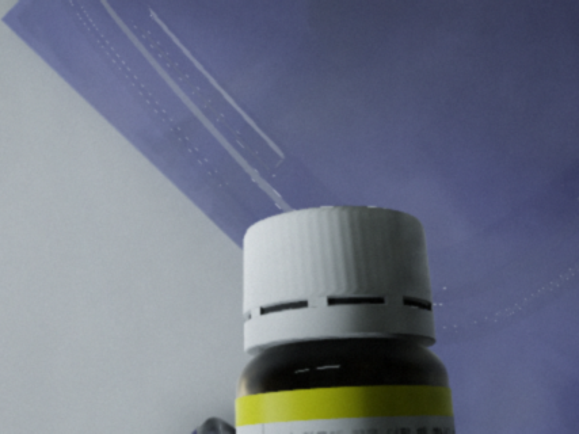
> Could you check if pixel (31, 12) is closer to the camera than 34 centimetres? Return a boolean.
true
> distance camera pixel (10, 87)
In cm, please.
Pixel (10, 87) sits about 19.8 centimetres away.
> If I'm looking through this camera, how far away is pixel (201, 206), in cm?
The camera is 19.0 centimetres from pixel (201, 206).
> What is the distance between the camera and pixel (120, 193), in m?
The depth is 0.193 metres.
